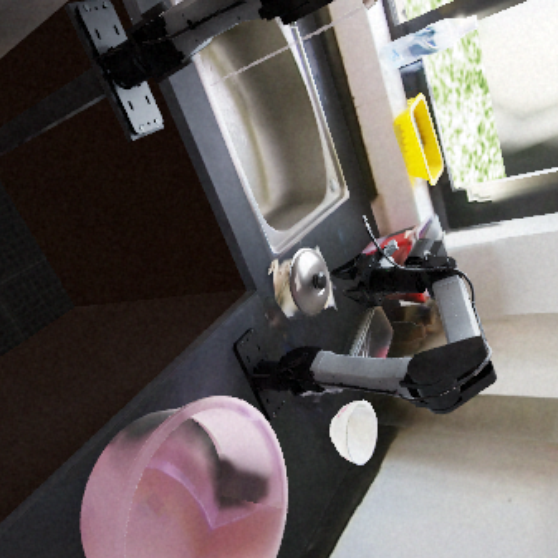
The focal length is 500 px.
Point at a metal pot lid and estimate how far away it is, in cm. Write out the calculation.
Pixel: (310, 288)
Edge pixels: (308, 248), (308, 316)
Apparent span = 316 - 248 = 68 px
Actual span ≈ 16.1 cm
Distance from the camera = focal length · actual span / apparent span = 500 · 16.1 / 68 = 118.4 cm
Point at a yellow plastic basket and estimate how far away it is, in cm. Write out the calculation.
Pixel: (421, 164)
Edge pixels: (407, 108), (429, 183)
Apparent span = √((429 - 407)² + (183 - 108)²) = 78 px
Actual span ≈ 20.0 cm
Distance from the camera = focal length · actual span / apparent span = 500 · 20.0 / 78 = 128.2 cm
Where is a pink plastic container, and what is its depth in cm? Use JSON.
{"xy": [209, 533], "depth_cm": 93.6}
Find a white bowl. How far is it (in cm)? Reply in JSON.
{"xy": [360, 416], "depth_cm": 132.9}
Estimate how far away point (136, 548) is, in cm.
81.3
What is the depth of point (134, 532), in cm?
81.2
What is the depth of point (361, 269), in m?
1.055
